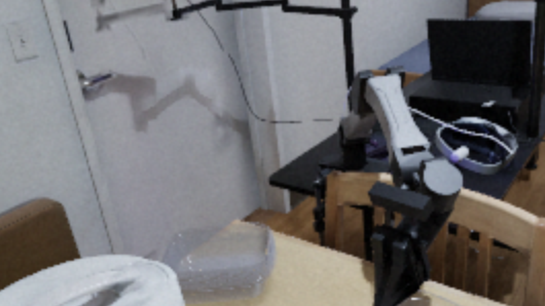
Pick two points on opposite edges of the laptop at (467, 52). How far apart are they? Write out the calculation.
Actual span ≈ 32.9 cm
Endpoints: (429, 51), (530, 54)
Span in the image = √((530 - 429)² + (54 - 51)²) = 101 px
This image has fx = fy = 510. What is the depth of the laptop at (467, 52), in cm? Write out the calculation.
Depth = focal length · actual span / span in the image = 510 · 32.9 / 101 = 166.1 cm
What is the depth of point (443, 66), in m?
1.807
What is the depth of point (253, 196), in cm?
268.6
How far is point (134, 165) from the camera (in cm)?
203.4
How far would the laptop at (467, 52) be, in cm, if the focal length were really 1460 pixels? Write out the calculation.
Depth = focal length · actual span / span in the image = 1460 · 32.9 / 101 = 475.6 cm
